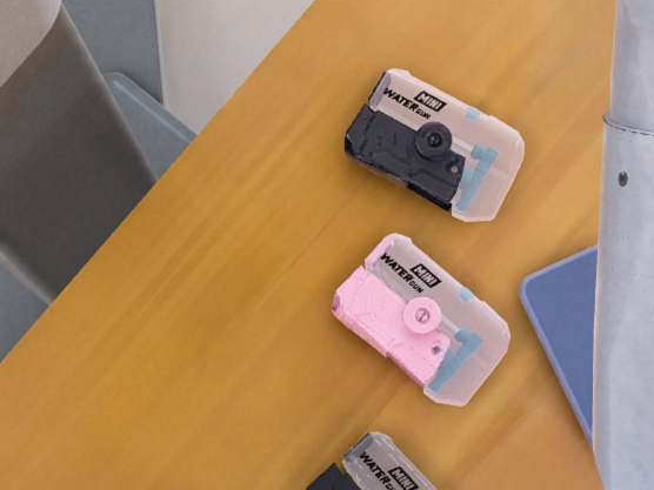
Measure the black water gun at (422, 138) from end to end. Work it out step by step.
Actual span ≈ 9.5 cm
Endpoints: (362, 106), (510, 186)
Apparent span = √((510 - 362)² + (186 - 106)²) = 168 px
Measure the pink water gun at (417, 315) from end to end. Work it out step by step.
Actual span ≈ 9.3 cm
Endpoints: (360, 266), (487, 376)
Apparent span = √((487 - 360)² + (376 - 266)²) = 168 px
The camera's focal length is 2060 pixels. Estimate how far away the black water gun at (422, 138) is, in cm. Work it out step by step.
Depth = focal length · actual span / apparent span = 2060 · 9.5 / 168 = 116.5 cm
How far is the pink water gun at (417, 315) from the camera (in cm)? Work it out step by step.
Depth = focal length · actual span / apparent span = 2060 · 9.3 / 168 = 114.0 cm
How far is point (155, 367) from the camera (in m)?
1.159
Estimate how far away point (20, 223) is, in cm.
128.4
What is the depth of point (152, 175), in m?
1.471
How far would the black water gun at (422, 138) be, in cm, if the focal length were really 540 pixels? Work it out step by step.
Depth = focal length · actual span / apparent span = 540 · 9.5 / 168 = 30.5 cm
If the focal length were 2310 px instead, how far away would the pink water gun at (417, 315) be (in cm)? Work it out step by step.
Depth = focal length · actual span / apparent span = 2310 · 9.3 / 168 = 127.9 cm
